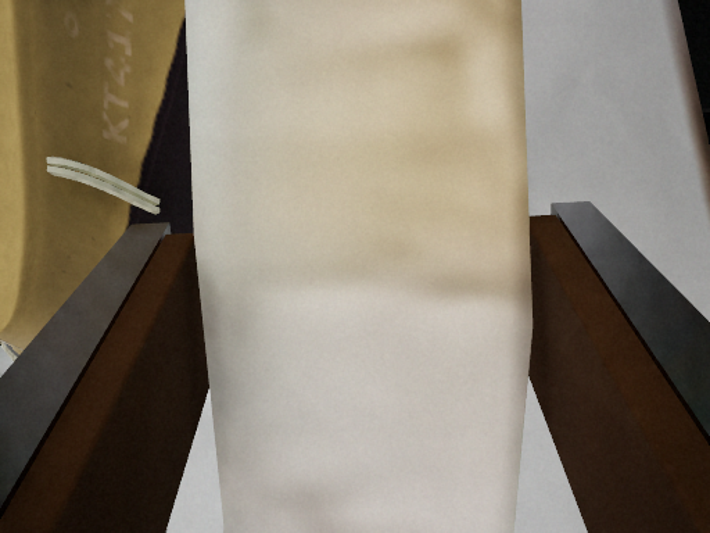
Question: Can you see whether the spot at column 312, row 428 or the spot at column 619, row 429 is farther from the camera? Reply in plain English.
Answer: the spot at column 312, row 428

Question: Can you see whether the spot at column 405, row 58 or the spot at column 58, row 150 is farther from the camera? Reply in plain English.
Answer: the spot at column 58, row 150

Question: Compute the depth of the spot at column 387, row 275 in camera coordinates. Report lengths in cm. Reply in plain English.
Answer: The spot at column 387, row 275 sits about 7 centimeters away.

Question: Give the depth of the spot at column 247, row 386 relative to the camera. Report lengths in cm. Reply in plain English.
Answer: Depth: 7 centimeters.

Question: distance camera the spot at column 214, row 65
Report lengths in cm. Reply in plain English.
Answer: Estimated at 8 centimeters.

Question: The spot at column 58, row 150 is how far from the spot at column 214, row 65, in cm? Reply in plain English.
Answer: 9 centimeters

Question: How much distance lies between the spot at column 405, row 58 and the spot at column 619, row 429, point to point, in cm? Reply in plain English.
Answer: I get 4 centimeters.

